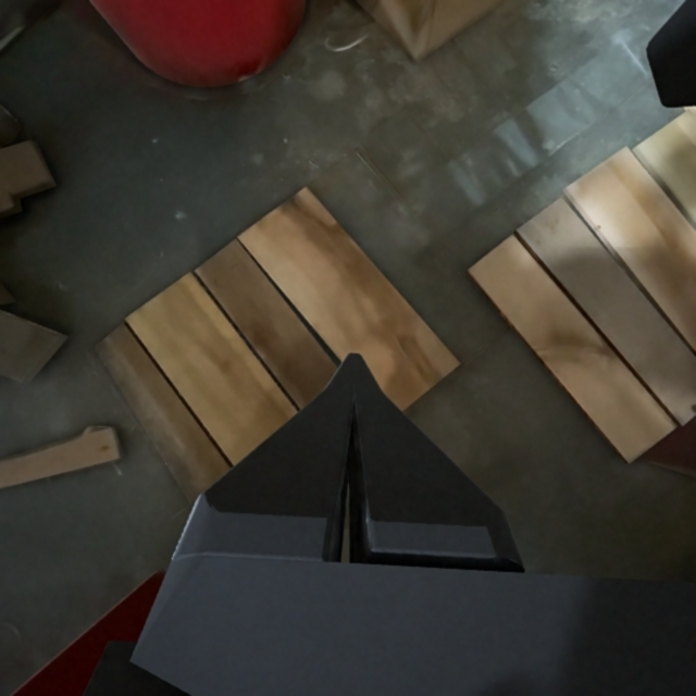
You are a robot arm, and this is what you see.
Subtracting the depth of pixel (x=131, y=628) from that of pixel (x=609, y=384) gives 0.048 m.
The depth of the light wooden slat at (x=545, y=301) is 0.291 m.
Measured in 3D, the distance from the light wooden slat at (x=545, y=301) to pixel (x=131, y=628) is 0.419 m.
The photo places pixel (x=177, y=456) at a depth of 0.289 m.
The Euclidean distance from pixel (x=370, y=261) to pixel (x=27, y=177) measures 0.329 m.
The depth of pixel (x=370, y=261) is 0.297 m.
